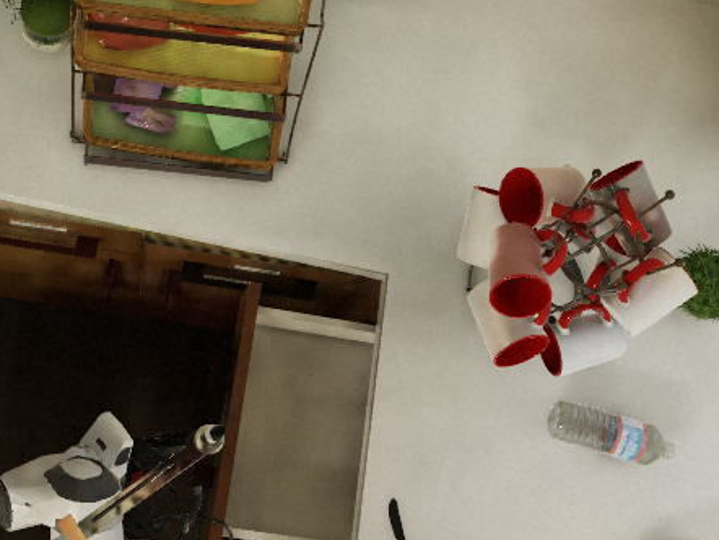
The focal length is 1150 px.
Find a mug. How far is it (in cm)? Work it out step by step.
Position in the image: (511, 283)
Edge pixels: (527, 226), (527, 316)
Apparent size = 316 - 226 = 90 px
Actual size ≈ 12.4 cm
Distance = focal length · actual size / apparent size = 1150 · 12.4 / 90 = 158.4 cm
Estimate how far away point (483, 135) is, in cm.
189.8
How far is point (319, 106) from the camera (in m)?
1.86
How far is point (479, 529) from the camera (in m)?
1.71
